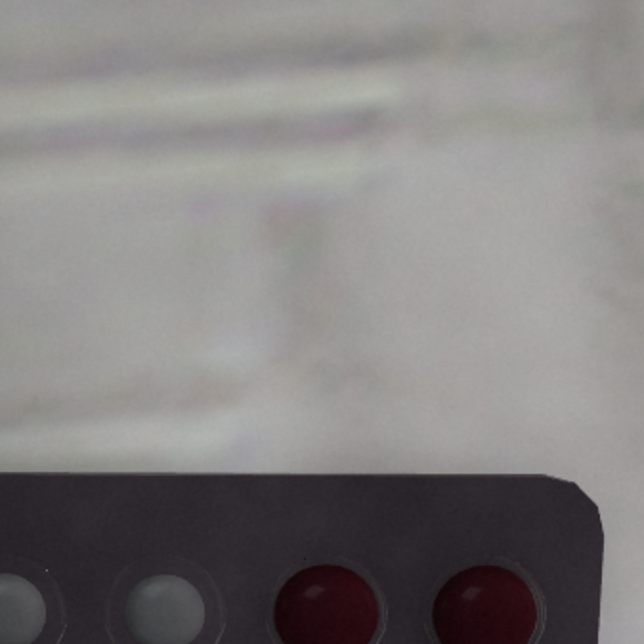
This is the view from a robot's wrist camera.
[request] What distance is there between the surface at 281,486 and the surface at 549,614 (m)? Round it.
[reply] 0.02 m
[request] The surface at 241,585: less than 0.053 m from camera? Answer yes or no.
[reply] no
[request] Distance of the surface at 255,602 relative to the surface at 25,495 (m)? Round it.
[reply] 0.02 m
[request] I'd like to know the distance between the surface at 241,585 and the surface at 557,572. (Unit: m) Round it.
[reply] 0.02 m
